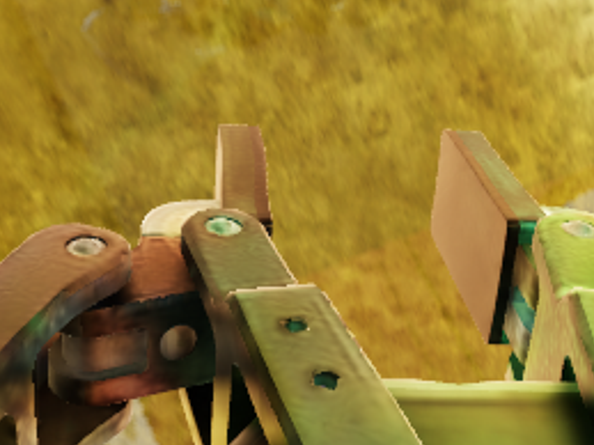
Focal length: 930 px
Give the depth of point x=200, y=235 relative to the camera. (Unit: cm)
12.3 centimeters.
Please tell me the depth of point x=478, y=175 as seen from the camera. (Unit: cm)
15.3 centimeters.
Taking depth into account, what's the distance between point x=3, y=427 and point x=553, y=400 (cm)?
6.0 centimeters.
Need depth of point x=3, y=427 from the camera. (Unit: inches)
4.1 inches.
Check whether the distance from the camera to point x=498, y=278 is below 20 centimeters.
Yes.
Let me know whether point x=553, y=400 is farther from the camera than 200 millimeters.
No.
